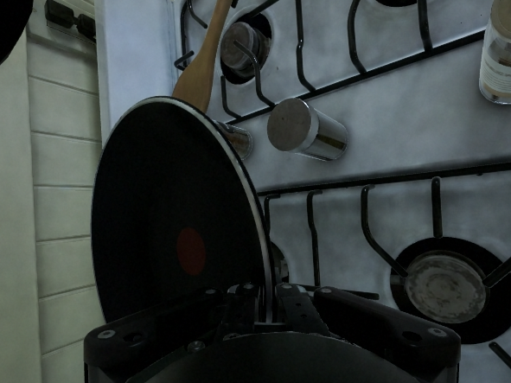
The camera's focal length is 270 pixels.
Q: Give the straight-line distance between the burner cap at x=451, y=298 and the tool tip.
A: Right now, the burner cap at x=451, y=298 is 7.3 in from the gripper tips.
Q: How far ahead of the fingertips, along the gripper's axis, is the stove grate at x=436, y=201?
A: Along the gripper's pointing direction, the stove grate at x=436, y=201 lies ahead of the fingertips by 1.6 in.
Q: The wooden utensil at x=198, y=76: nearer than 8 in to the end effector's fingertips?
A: No
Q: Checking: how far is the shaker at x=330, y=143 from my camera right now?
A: Seen from the camera, the shaker at x=330, y=143 lies at a depth of 10.0 in.
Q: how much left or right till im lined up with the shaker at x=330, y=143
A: The sideways correction needed to align the end effector with the shaker at x=330, y=143 is 2.5 in to the right.
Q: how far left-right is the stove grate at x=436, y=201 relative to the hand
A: The side-to-side move that centers the gripper on the stove grate at x=436, y=201 is 5.5 in to the right.
